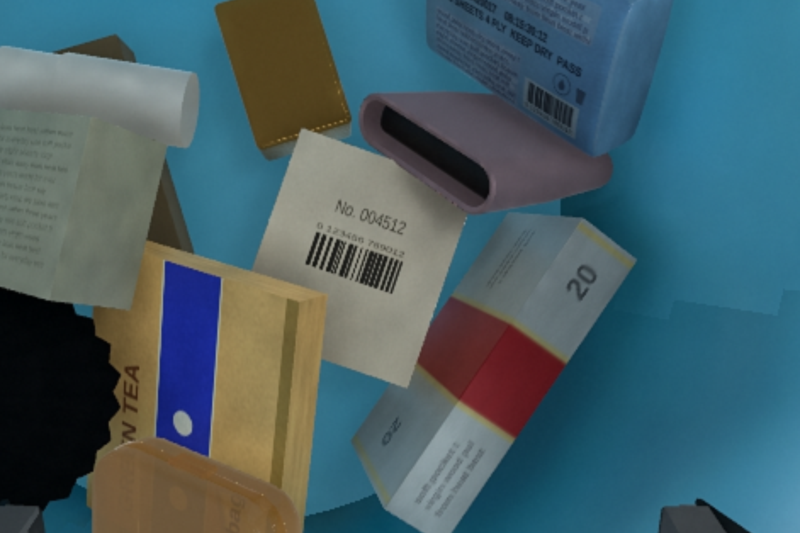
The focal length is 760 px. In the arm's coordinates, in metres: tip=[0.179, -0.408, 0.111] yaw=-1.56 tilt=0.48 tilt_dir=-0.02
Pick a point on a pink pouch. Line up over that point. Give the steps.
Pink pouch: pixel (435, 129)
Going straight down, the gripper lands at: (361, 458)
Error right in the image ≈ 0.019 m
Error up in the image ≈ 0.089 m
Image right, in the arm's axes = (cos(yaw), sin(yaw)) = (cos(-1.56), sin(-1.56)) = (0.011, -1.000)
Image up, in the arm's axes = (-sin(yaw), cos(yaw)) = (1.000, 0.011)
Move = error right × image right + error up × image up = 0.019 × (0.011, -1.000) + 0.089 × (1.000, 0.011) = (0.089, -0.018) m
Goal = tip + move = (0.179, -0.408) + (0.089, -0.018) = (0.268, -0.426) m
Distance to move = √(0.089² + (-0.018)²) = 0.091 m
Lined up before moving (within 0.02 m)? 0.091 ≥ 0.02, so no
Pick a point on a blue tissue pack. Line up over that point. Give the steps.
Blue tissue pack: pixel (580, 28)
Going straight down, the gripper lands at: (361, 458)
Error right in the image ≈ 0.053 m
Error up in the image ≈ 0.111 m
Image right, in the arm's axes = (cos(yaw), sin(yaw)) = (cos(-1.56), sin(-1.56)) = (0.011, -1.000)
Image up, in the arm's axes = (-sin(yaw), cos(yaw)) = (1.000, 0.011)
Move = error right × image right + error up × image up = 0.053 × (0.011, -1.000) + 0.111 × (1.000, 0.011) = (0.112, -0.052) m
Goal = tip + move = (0.179, -0.408) + (0.112, -0.052) = (0.291, -0.460) m
Distance to move = √(0.112² + (-0.052)²) = 0.123 m
Lined up before moving (within 0.02 m)? 0.123 ≥ 0.02, so no
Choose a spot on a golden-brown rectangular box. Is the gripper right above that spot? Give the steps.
Golden-brown rectangular box: pixel (292, 63)
Going straight down, the gripper lands at: (361, 458)
Error right in the image ≈ -0.022 m
Error up in the image ≈ 0.118 m
Image right, in the arm's axes = (cos(yaw), sin(yaw)) = (cos(-1.56), sin(-1.56)) = (0.011, -1.000)
Image up, in the arm's axes = (-sin(yaw), cos(yaw)) = (1.000, 0.011)
Move = error right × image right + error up × image up = -0.022 × (0.011, -1.000) + 0.118 × (1.000, 0.011) = (0.118, 0.023) m
Goal = tip + move = (0.179, -0.408) + (0.118, 0.023) = (0.297, -0.385) m
Distance to move = √(0.118² + 0.023²) = 0.120 m
Lined up (within 0.02 m)? 0.120 ≥ 0.02, so no
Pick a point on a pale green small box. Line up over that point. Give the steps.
Pale green small box: pixel (99, 202)
Going straight down, the gripper lands at: (361, 458)
Error right in the image ≈ -0.067 m
Error up in the image ≈ 0.069 m
Image right, in the arm's axes = (cos(yaw), sin(yaw)) = (cos(-1.56), sin(-1.56)) = (0.011, -1.000)
Image up, in the arm's axes = (-sin(yaw), cos(yaw)) = (1.000, 0.011)
Move = error right × image right + error up × image up = -0.067 × (0.011, -1.000) + 0.069 × (1.000, 0.011) = (0.068, 0.068) m
Goal = tip + move = (0.179, -0.408) + (0.068, 0.068) = (0.247, -0.340) m
Distance to move = √(0.068² + 0.068²) = 0.096 m
Lined up before moving (within 0.02 m)? 0.096 ≥ 0.02, so no
